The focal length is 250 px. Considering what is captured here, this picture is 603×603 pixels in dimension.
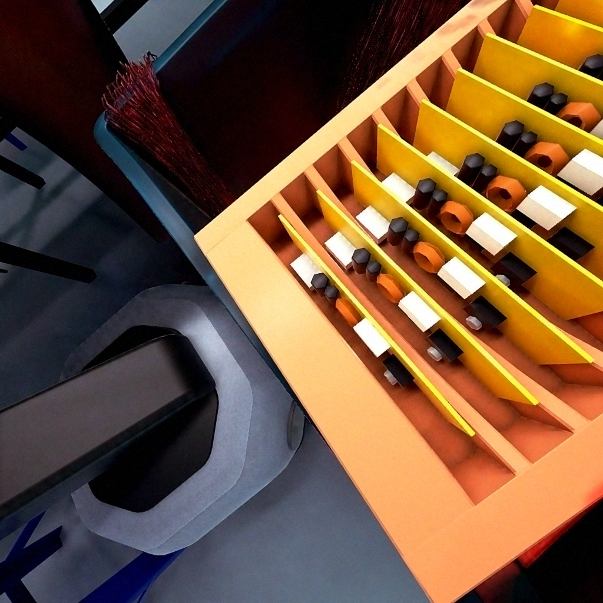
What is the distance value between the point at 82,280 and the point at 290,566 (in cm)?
112.3

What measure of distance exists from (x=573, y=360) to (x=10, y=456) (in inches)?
20.94

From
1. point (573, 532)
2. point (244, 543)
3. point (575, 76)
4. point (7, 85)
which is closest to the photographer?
point (575, 76)

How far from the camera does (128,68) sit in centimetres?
19.5

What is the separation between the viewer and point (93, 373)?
15.17 inches

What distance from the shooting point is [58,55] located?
0.207 metres

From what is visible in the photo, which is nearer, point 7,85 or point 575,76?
point 575,76

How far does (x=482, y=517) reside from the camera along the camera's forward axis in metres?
0.067

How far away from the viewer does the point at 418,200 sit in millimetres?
106

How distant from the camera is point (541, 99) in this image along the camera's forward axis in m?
0.098

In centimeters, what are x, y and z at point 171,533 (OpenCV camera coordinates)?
(-22.9, 40.7, 44.4)

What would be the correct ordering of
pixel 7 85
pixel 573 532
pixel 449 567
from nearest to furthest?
pixel 449 567, pixel 7 85, pixel 573 532

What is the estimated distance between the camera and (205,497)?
0.440 metres

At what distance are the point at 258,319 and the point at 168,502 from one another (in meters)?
0.541

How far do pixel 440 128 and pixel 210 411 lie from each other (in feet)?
1.631

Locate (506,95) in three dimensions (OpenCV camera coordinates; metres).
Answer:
(0.078, -0.078, 0.096)

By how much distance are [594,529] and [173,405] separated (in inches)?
19.50

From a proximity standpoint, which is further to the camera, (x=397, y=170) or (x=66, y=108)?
(x=66, y=108)

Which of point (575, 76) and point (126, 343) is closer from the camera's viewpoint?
point (575, 76)

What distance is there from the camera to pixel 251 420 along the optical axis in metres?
0.452

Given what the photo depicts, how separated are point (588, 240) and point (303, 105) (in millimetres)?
318

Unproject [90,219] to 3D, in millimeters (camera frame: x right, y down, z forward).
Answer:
(-853, -330, 1022)

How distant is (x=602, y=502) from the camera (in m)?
0.239
